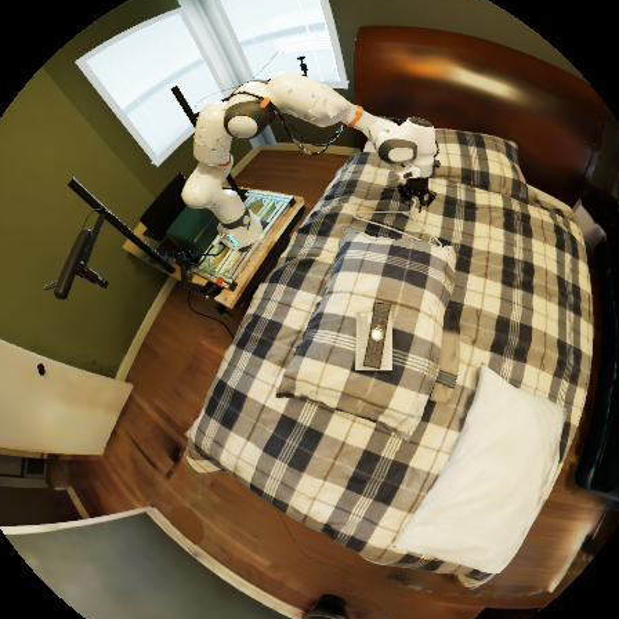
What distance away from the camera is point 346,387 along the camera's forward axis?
72.4cm

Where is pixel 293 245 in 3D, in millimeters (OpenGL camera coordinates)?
(-72, 292, -1133)

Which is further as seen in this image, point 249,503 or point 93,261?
point 93,261

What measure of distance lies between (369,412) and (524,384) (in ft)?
1.941

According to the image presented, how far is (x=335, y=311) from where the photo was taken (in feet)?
2.605

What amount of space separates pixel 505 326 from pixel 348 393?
64.0 cm

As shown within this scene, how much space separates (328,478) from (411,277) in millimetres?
712

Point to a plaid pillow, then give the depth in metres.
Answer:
(415,268), 0.784 metres

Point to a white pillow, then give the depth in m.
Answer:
(487,502), 0.472 m

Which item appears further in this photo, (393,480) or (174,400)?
(174,400)

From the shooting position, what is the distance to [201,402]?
5.227 ft

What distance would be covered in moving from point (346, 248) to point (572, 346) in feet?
3.409

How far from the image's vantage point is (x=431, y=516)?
52.0 cm

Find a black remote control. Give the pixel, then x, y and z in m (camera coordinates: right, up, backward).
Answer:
[375,343], at (0.183, -0.093, -0.688)

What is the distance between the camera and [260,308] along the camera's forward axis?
1028 mm

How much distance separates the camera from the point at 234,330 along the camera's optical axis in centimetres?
175.5

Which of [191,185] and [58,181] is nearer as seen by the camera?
[191,185]

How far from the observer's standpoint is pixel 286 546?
1.081m

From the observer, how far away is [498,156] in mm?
944

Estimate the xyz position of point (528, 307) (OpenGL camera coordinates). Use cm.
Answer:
(86.1, 2.2, -74.4)
